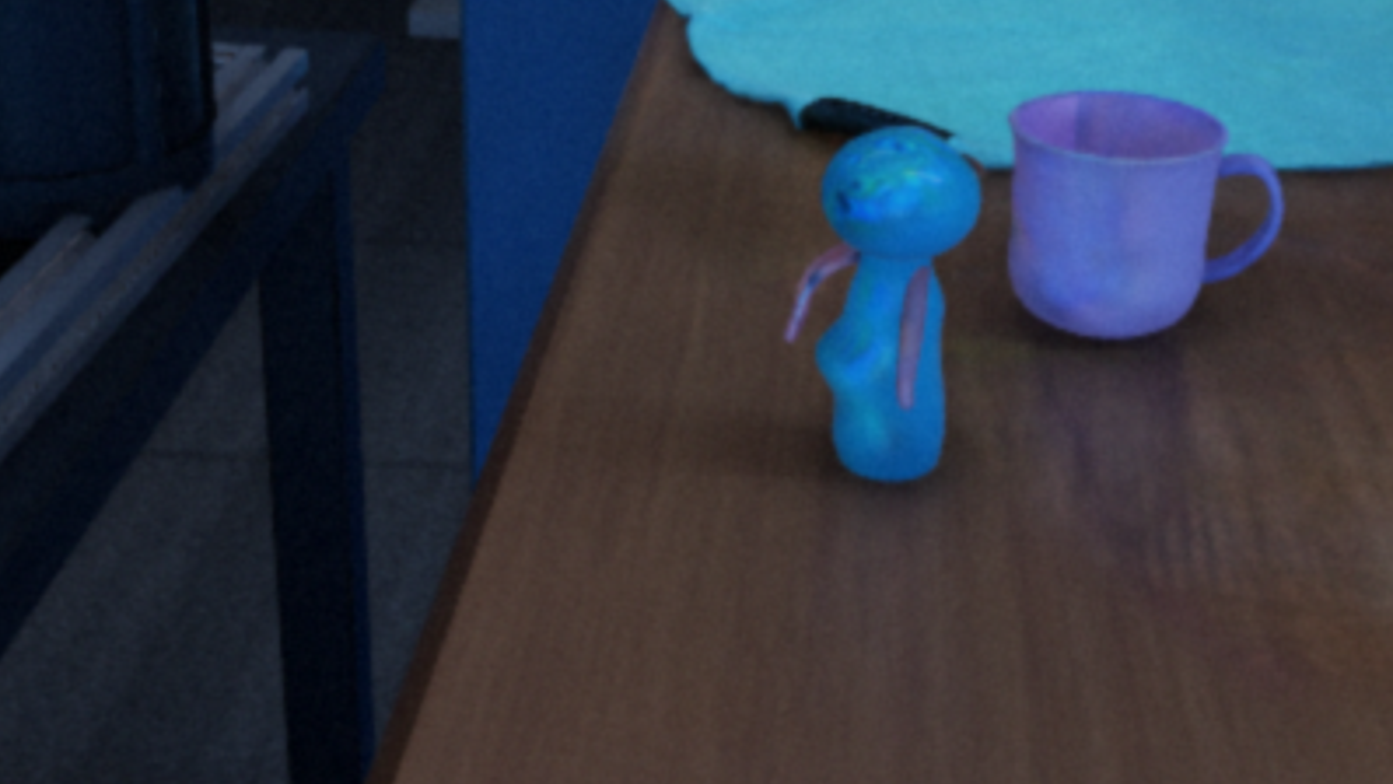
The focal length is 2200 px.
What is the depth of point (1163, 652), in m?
0.397
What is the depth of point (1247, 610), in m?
0.412
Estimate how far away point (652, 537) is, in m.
0.423
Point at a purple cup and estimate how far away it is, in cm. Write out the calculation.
Location: (1128, 183)
Edges: (1011, 215), (1281, 215)
Size in pixels = 1281 - 1011 = 270 px
True size ~ 6.4 cm
Distance from the camera = focal length * true size / size in pixels = 2200 * 6.4 / 270 = 52.1 cm
